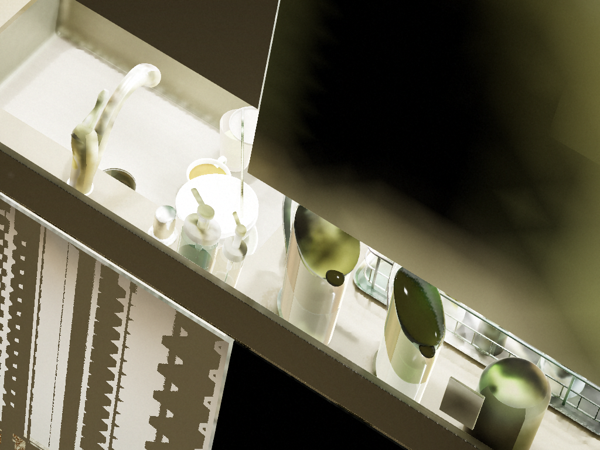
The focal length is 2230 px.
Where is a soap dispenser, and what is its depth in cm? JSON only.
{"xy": [227, 269], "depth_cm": 407.3}
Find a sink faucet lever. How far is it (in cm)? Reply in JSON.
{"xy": [101, 98], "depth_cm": 411.0}
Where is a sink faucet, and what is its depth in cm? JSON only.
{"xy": [86, 152], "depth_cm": 413.2}
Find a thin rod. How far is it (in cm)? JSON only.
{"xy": [242, 183], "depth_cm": 439.3}
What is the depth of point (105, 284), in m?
4.24
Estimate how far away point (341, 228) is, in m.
3.72
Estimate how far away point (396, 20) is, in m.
3.32
